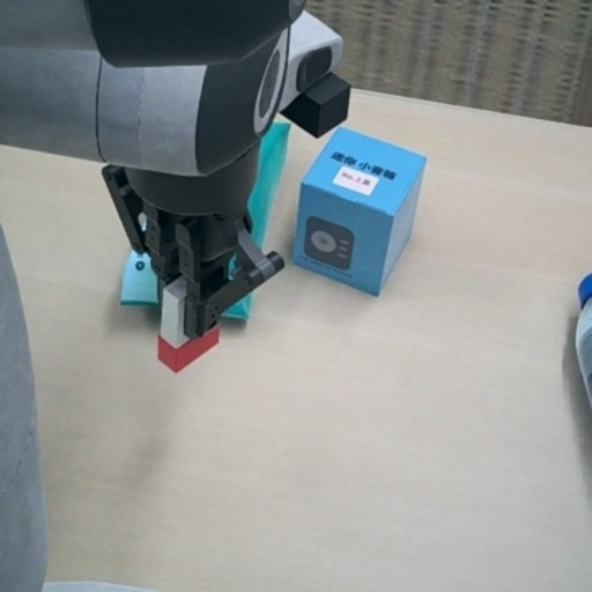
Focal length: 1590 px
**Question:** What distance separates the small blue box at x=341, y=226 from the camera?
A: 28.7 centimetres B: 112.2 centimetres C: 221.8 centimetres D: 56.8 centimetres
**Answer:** B: 112.2 centimetres

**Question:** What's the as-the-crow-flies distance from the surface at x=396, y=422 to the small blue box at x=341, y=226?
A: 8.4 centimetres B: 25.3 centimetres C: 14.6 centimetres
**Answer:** C: 14.6 centimetres

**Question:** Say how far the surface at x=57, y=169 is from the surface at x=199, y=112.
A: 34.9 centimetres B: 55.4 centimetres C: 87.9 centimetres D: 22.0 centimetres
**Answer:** B: 55.4 centimetres

